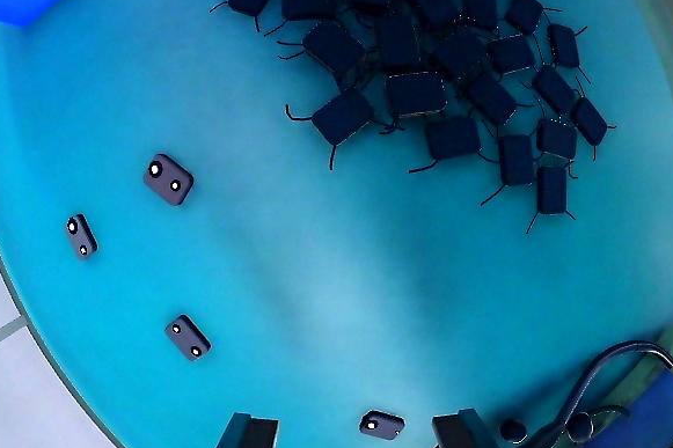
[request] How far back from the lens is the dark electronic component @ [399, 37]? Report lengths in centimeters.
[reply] About 8 centimeters.
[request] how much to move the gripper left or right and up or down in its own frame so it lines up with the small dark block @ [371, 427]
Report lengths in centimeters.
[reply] You'd move 1 centimeter right and 4 centimeters down.
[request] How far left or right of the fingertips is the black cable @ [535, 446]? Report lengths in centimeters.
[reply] Right 8 centimeters.
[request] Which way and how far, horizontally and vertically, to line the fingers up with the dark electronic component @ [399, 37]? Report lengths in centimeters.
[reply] Right 1 centimeter, up 12 centimeters.
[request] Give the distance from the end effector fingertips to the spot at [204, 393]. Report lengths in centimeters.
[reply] About 8 centimeters.
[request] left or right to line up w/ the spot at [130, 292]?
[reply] Left.
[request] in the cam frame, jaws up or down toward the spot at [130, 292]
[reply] Up.
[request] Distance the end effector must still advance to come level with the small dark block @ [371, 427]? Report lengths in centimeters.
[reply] About 4 centimeters.
